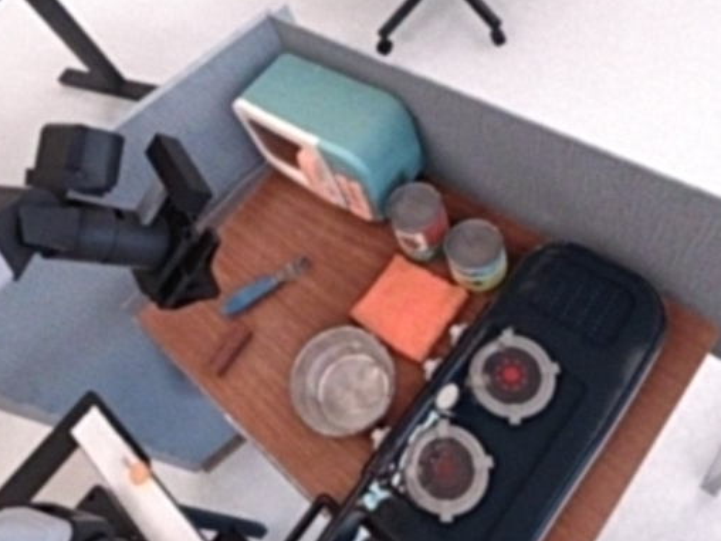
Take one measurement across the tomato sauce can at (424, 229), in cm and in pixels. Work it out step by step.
Physical span ≈ 10.0 cm
Edges: (404, 185), (437, 258)
Span in the image = √((437 - 404)² + (258 - 185)²) = 80 px
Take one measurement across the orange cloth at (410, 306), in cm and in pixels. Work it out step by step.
Physical span ≈ 10.4 cm
Edges: (376, 282), (443, 330)
Span in the image = √((443 - 376)² + (330 - 282)²) = 82 px
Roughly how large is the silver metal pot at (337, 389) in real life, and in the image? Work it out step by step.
Physical span ≈ 11.9 cm
Edges: (342, 326), (342, 436)
Span in the image = 436 - 326 = 110 px
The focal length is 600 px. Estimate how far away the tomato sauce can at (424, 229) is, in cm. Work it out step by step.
Depth = focal length · physical span / span in the image = 600 · 10.0 / 80 = 75.0 cm
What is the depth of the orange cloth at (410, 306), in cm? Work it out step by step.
Depth = focal length · physical span / span in the image = 600 · 10.4 / 82 = 76.1 cm
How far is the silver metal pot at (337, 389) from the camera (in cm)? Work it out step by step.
Depth = focal length · physical span / span in the image = 600 · 11.9 / 110 = 64.9 cm
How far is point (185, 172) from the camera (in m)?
0.548
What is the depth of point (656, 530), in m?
1.120
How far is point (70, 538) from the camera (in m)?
0.521
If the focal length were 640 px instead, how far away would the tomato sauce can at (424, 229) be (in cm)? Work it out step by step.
Depth = focal length · physical span / span in the image = 640 · 10.0 / 80 = 80.0 cm
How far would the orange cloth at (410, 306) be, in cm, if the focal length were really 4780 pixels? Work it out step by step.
Depth = focal length · physical span / span in the image = 4780 · 10.4 / 82 = 606.2 cm
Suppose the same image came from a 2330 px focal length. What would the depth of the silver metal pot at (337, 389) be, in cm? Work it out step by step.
Depth = focal length · physical span / span in the image = 2330 · 11.9 / 110 = 252.1 cm
